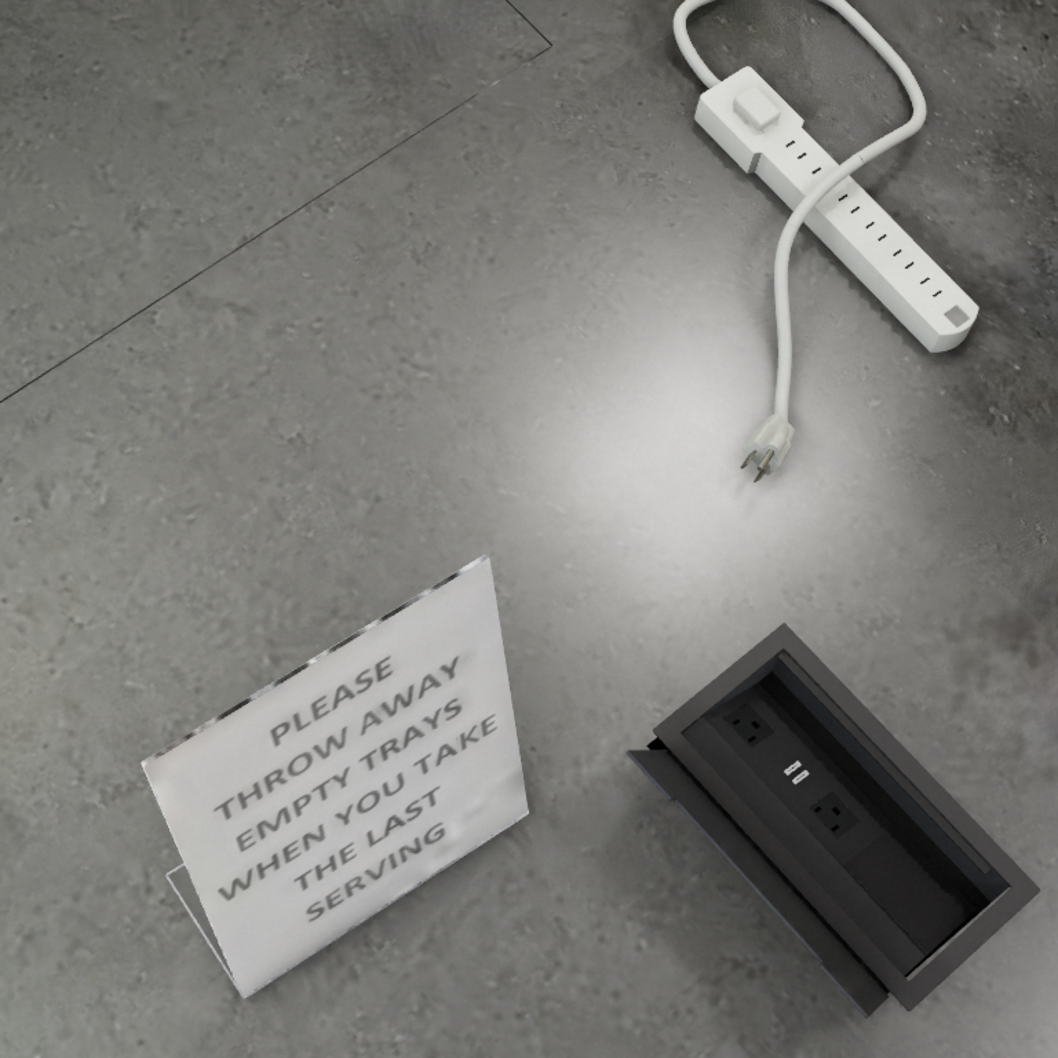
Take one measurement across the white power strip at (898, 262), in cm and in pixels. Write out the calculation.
True size ≈ 4.4 cm
Opposite edges: (870, 290), (917, 245)
Apparent size = √((917 − 870)² + (290 − 245)²) = 65 px
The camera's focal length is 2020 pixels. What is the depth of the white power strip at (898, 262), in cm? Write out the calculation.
Distance = focal length × true size ÷ apparent size = 2020 × 4.4 ÷ 65 = 136.7 cm
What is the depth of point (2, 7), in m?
1.478
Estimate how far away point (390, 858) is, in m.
1.176
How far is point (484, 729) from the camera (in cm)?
114.3
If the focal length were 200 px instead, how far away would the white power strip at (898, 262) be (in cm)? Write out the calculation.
Distance = focal length × true size ÷ apparent size = 200 × 4.4 ÷ 65 = 13.5 cm
